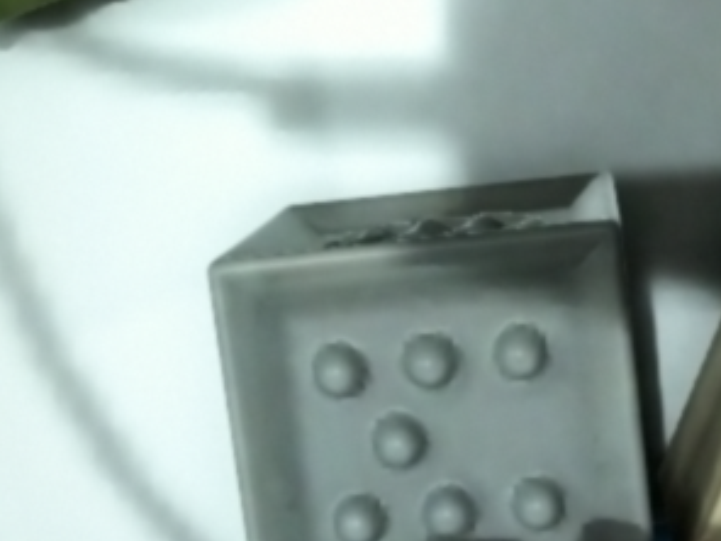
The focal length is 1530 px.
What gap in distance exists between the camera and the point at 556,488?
0.20 metres

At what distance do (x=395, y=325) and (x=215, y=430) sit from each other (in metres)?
0.07

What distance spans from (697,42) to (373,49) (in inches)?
2.05

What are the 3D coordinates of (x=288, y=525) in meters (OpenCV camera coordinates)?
(-0.010, 0.034, 0.209)

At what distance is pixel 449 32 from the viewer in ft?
0.80

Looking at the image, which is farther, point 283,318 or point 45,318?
point 45,318

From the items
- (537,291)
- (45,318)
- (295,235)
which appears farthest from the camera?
(45,318)

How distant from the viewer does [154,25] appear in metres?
0.25

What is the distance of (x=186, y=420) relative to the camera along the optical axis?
0.862 feet

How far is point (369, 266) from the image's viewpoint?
0.20m

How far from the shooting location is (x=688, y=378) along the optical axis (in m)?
0.25

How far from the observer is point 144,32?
25.1 centimetres

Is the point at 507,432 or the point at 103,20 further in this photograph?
the point at 103,20

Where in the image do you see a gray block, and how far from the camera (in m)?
(490, 420), 0.204 m

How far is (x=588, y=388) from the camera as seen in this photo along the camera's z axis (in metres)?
0.20

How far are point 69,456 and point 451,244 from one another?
0.10m

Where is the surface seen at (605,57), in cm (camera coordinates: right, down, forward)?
(3.9, -3.4, 24.2)
